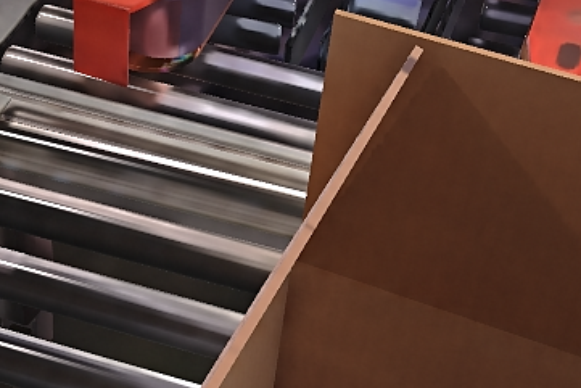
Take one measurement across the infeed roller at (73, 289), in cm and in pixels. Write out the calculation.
Physical span ≈ 3.8 cm
Edge pixels: (65, 316), (79, 269)
Apparent span = √((79 − 65)² + (316 − 269)²) = 49 px
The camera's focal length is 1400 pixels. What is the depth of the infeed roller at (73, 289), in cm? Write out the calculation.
Depth = focal length × physical span ÷ apparent span = 1400 × 3.8 ÷ 49 = 108.6 cm
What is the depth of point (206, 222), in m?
1.24
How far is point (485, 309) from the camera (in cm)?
59.3
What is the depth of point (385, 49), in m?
0.54
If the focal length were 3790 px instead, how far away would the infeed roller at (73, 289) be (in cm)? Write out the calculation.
Depth = focal length × physical span ÷ apparent span = 3790 × 3.8 ÷ 49 = 293.9 cm
